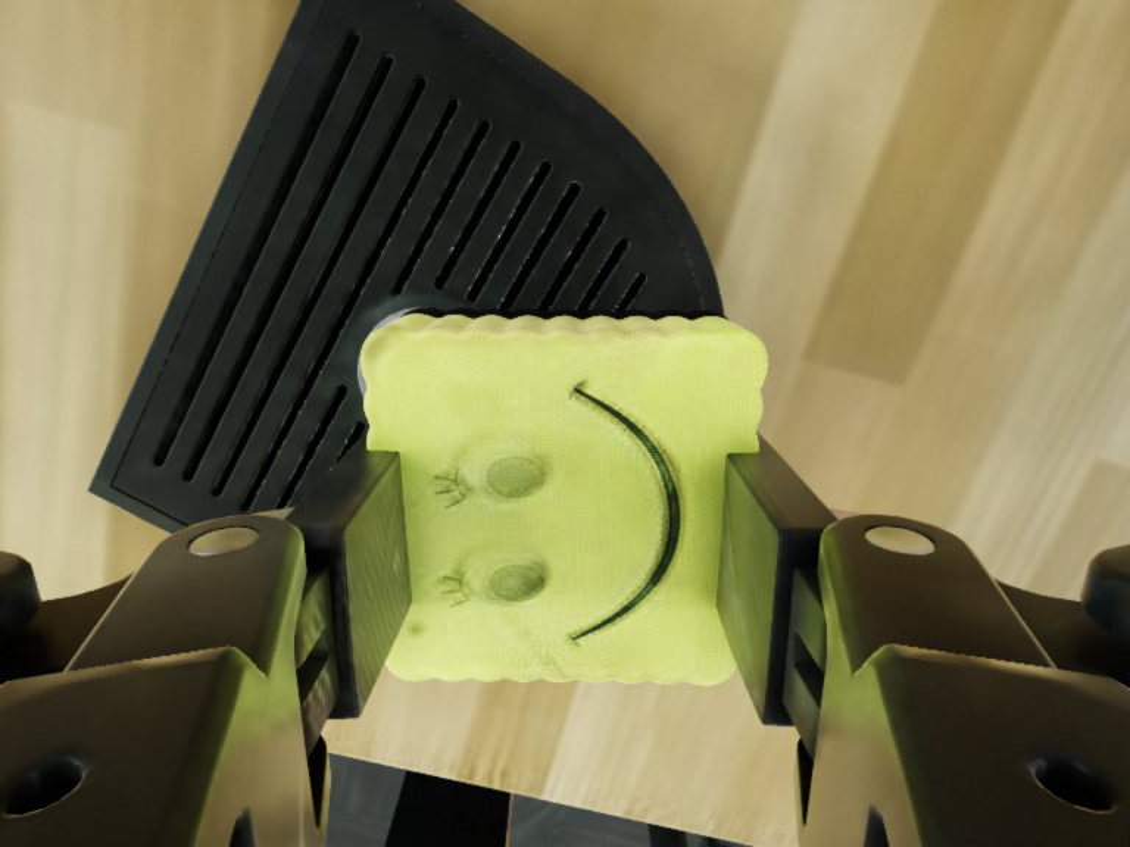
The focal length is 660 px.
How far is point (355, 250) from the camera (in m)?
0.124
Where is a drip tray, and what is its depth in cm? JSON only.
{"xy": [190, 277], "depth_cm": 12.6}
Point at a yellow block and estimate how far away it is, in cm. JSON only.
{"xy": [487, 430], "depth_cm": 8.3}
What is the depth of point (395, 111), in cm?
11.6
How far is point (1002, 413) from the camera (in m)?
0.164
